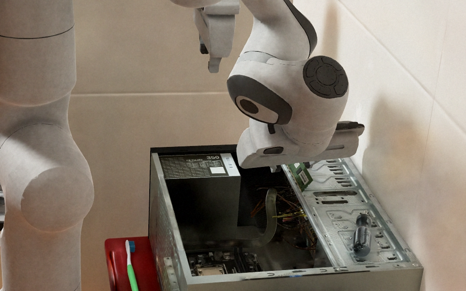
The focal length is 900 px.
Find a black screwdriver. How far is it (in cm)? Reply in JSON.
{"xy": [361, 244], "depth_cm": 133.3}
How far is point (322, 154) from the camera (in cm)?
149.6
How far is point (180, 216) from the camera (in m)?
1.56
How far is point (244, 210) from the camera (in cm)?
169.5
